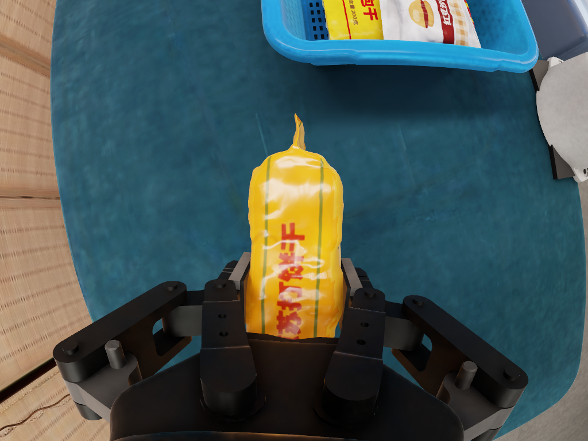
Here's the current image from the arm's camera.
Euclidean point (429, 86)–the yellow snack pack at (284, 274): 30 cm.
point (169, 344) distance from viewpoint: 10 cm.
the blue basket at (283, 34) distance to camera: 20 cm.
the yellow snack pack at (284, 274) depth (from camera): 12 cm.
camera-to-point (186, 413) distance: 5 cm.
spatial distance the blue basket at (283, 34) to point (186, 413): 24 cm.
